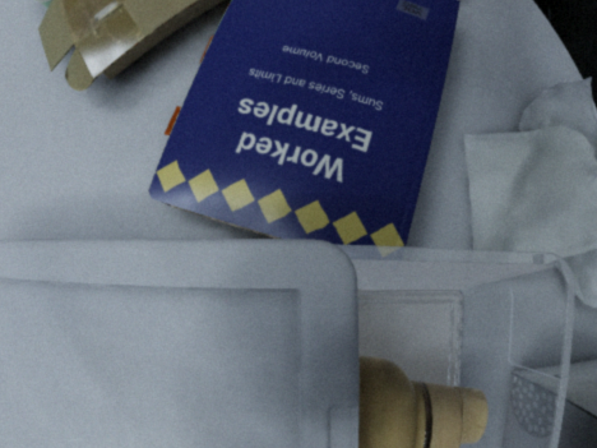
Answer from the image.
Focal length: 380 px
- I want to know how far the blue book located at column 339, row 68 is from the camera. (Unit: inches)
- 10.2 in
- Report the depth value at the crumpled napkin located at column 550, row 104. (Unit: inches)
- 10.3 in
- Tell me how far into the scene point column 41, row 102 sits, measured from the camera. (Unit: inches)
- 12.7 in
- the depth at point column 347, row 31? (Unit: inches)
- 10.4 in
